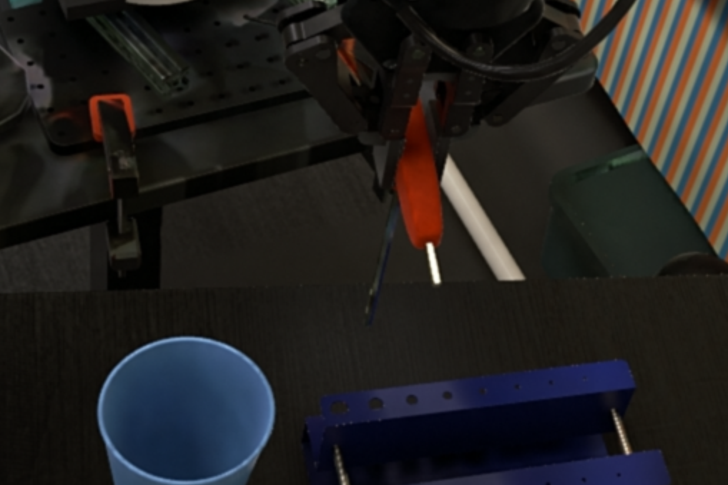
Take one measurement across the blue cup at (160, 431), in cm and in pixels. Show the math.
Real size ≈ 8.7 cm
Endpoints: (100, 431), (271, 431)
Size in the image = 271 - 100 = 171 px
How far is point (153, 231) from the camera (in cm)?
176.7
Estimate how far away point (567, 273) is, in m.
2.32
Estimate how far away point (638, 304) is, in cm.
114.3
